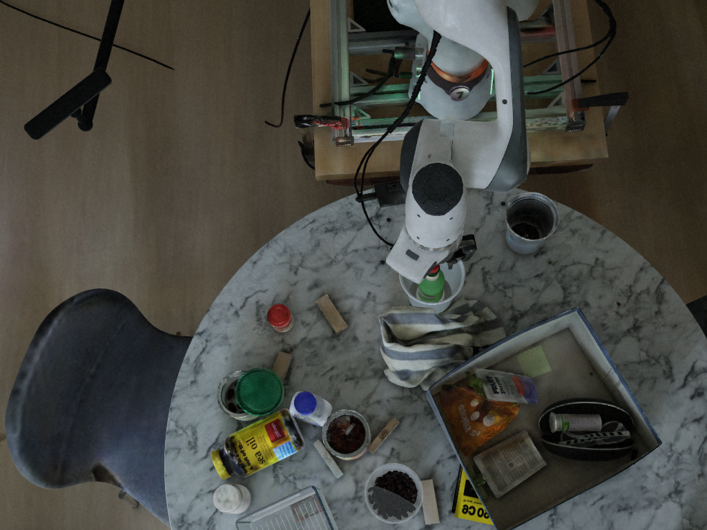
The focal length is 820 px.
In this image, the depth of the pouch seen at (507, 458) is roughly 4.8 feet.
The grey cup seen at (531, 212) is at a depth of 5.1 feet.
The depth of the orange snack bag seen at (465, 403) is 4.8 feet.
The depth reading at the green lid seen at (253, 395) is 4.9 feet.
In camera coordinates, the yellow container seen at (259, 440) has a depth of 4.7 feet.
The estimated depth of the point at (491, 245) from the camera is 5.3 feet.
